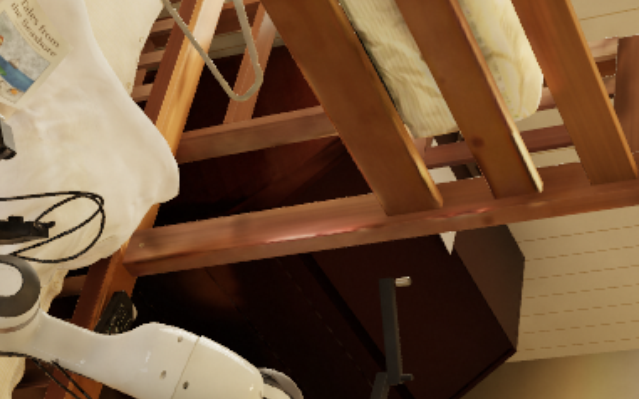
The depth at the book at (15,64) is 6.9 ft.
Point (166,82) is at a depth of 9.2 ft.
The depth of point (4,111) is 6.8 ft.
